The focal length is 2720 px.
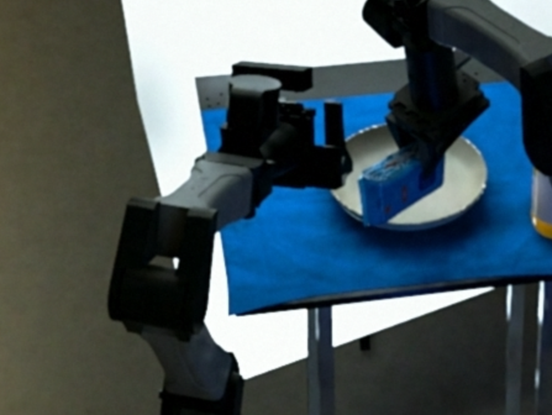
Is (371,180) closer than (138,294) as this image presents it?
No

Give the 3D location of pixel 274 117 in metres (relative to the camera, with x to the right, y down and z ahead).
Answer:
(-0.001, -0.098, 2.982)

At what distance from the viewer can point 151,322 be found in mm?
2718

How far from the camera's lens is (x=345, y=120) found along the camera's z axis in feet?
11.46

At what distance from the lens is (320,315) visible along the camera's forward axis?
336.2 centimetres

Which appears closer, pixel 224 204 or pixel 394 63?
pixel 224 204

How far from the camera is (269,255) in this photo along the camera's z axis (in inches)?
129.80

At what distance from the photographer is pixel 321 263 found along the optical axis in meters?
3.28

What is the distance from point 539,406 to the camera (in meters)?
3.49

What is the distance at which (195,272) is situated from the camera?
270.0 centimetres

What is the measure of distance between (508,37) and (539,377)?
2.177 feet

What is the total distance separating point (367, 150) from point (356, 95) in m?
0.12

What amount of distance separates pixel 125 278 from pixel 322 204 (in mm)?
689

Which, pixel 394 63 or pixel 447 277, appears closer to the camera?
pixel 447 277

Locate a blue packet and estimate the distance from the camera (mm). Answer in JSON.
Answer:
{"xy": [397, 184], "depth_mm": 3185}

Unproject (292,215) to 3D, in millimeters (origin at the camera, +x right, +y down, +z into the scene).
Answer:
(20, 10, 3352)

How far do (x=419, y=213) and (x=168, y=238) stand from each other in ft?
2.17

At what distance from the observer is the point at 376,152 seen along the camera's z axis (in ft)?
11.27
